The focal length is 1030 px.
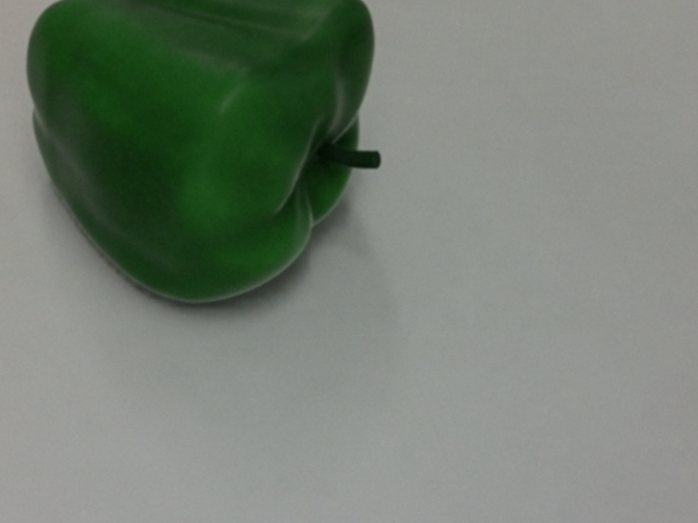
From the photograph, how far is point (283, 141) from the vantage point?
24.7cm

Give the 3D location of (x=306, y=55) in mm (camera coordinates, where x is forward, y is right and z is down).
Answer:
(248, -10, -49)

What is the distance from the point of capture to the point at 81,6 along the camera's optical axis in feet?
0.872

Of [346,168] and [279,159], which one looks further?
[346,168]

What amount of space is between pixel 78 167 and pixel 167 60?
42mm

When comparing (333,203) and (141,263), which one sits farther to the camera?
(333,203)

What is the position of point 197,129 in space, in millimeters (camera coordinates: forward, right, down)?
(236, -35, -30)

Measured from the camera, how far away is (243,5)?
26.2 cm

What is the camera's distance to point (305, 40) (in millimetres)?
251

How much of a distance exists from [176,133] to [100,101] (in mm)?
23

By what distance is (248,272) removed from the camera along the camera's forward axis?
0.258 metres

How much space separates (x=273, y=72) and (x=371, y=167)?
38 millimetres

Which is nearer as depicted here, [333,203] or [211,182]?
[211,182]

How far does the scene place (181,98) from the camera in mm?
237

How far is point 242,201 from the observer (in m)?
0.245

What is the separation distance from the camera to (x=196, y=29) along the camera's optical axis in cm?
25.1

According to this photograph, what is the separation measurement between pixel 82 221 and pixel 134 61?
5.3 cm

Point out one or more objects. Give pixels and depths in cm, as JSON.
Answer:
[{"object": "green pepper", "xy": [139, 66], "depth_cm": 24.2}]
